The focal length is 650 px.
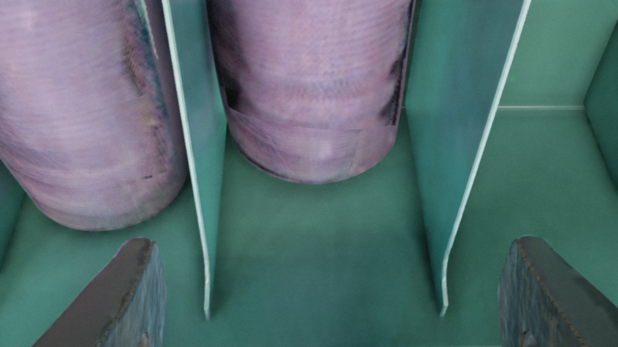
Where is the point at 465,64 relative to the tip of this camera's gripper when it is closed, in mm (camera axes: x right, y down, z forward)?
(30, -39, 40)

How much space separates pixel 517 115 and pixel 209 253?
11.2 centimetres

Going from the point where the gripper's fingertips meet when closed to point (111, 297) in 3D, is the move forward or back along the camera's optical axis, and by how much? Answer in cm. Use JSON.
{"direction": "back", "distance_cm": 1.9}

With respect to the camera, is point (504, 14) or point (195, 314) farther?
point (195, 314)

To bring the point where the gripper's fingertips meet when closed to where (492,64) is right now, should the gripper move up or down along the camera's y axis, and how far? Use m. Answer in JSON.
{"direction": "up", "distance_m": 0.036}

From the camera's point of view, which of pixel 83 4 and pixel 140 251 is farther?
pixel 83 4

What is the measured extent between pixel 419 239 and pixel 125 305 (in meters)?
0.111

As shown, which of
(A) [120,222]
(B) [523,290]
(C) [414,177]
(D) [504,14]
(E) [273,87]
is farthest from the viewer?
(C) [414,177]

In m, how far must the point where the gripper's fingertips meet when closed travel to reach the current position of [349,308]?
0.066

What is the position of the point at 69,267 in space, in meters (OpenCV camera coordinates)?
(-0.063, 0.025, 0.172)

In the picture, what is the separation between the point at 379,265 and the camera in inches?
6.88

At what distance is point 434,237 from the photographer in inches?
6.73

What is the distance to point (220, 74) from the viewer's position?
0.162m

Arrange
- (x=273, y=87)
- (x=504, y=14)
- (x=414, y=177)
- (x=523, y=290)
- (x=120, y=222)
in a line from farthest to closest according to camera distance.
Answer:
1. (x=414, y=177)
2. (x=120, y=222)
3. (x=273, y=87)
4. (x=504, y=14)
5. (x=523, y=290)

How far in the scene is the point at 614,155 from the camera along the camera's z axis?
7.63 inches

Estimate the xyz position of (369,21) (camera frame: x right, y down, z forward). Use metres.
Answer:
(0.013, -0.033, 0.140)

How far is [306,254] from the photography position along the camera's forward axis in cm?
17.6

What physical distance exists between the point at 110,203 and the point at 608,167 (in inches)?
5.73

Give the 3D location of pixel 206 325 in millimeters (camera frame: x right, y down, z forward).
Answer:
(-25, 38, 162)

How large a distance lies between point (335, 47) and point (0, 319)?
106 millimetres

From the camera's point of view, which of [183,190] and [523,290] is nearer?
[523,290]

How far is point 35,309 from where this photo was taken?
0.164 metres

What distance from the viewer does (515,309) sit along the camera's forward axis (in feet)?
0.320

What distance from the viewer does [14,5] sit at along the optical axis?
11.4 centimetres

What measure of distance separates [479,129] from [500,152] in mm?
73

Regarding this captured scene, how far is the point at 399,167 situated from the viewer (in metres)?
0.197
